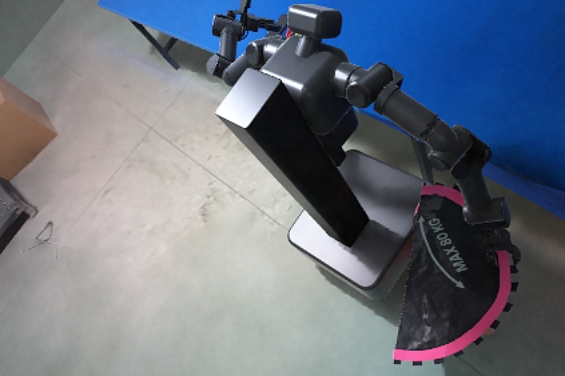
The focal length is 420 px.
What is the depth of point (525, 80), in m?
1.60
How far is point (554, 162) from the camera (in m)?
1.46
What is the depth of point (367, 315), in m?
2.25
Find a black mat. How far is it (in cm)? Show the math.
Location: (478, 291)
Edge pixels: (407, 271), (516, 287)
Size in the image = sqrt((516 - 407)**2 + (287 - 271)**2) = 110 px
Physical size ~ 40.3 cm
Distance from the camera = focal length * physical size / size in the image = 420 * 40.3 / 110 = 153.9 cm
